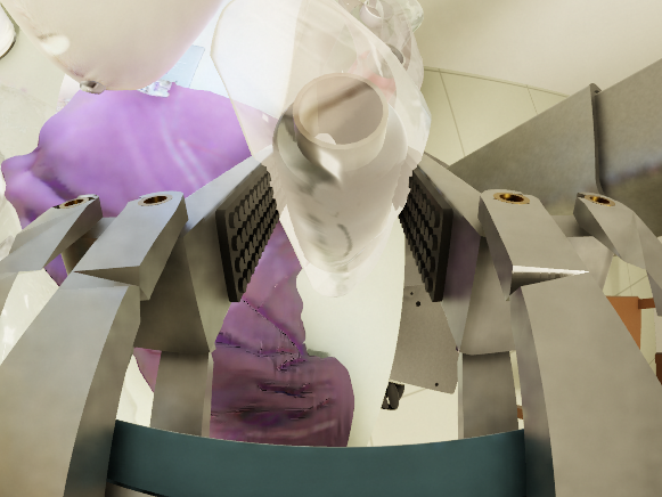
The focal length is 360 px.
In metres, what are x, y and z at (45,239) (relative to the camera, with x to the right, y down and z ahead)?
(-0.041, 0.000, 0.041)

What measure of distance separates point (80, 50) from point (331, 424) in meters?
0.279

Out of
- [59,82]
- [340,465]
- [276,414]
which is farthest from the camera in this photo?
[59,82]

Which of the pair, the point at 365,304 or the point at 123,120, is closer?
the point at 123,120

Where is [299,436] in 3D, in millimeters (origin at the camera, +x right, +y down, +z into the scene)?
(-25, 140, 243)

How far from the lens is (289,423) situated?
0.237 m

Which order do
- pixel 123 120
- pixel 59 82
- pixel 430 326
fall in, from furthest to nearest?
pixel 430 326 → pixel 59 82 → pixel 123 120

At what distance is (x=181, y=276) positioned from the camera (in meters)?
0.053

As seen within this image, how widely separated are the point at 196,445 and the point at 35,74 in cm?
42.2

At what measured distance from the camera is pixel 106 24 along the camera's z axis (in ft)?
0.267

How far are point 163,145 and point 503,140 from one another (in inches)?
14.74

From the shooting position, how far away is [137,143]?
0.197 metres

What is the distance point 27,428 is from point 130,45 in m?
0.127

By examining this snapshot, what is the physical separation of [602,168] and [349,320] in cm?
26.5

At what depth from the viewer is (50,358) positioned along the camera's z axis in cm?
1.9

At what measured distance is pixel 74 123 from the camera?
7.33 inches

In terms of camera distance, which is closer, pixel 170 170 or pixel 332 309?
pixel 170 170

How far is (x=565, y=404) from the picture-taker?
0.052ft

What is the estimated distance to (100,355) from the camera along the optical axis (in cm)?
2.0

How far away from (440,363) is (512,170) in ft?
1.861

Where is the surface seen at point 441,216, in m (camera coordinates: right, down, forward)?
(0.020, -0.006, 0.063)

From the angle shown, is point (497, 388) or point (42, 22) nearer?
point (497, 388)

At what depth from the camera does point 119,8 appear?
0.077 m
